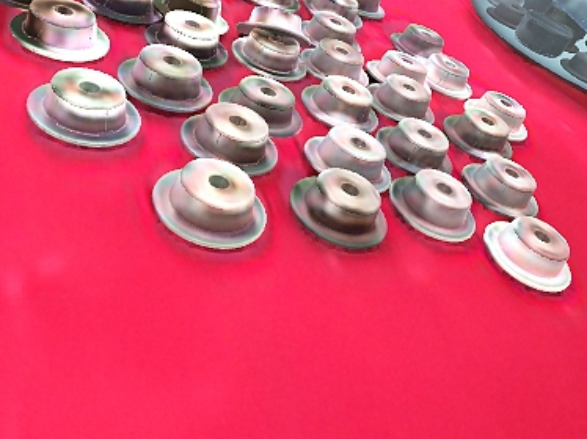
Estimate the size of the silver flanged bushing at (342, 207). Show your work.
Physical size ≈ 3.3 cm
Edge pixels: (295, 184), (387, 230)
Size in pixels = √((387 - 295)² + (230 - 184)²) = 103 px
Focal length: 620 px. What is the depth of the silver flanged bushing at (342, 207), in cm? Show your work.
Depth = focal length × physical size / size in pixels = 620 × 3.3 / 103 = 19.9 cm
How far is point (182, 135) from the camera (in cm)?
20.0
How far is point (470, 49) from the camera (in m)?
0.38
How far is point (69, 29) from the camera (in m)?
0.21
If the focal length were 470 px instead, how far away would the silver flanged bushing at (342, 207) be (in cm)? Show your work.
Depth = focal length × physical size / size in pixels = 470 × 3.3 / 103 = 15.1 cm
